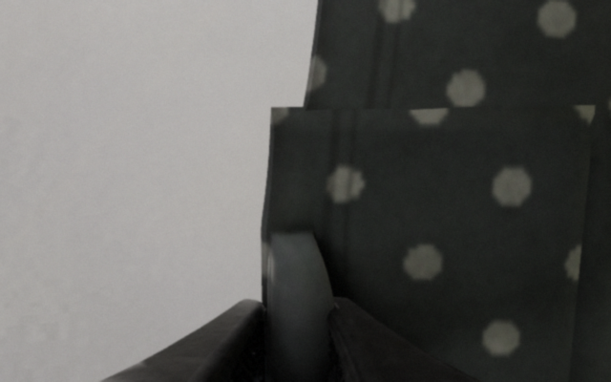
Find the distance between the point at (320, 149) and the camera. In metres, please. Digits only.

0.073

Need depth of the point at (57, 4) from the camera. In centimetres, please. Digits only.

28.3

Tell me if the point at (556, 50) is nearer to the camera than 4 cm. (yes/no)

no

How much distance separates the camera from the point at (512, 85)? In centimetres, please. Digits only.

7.2

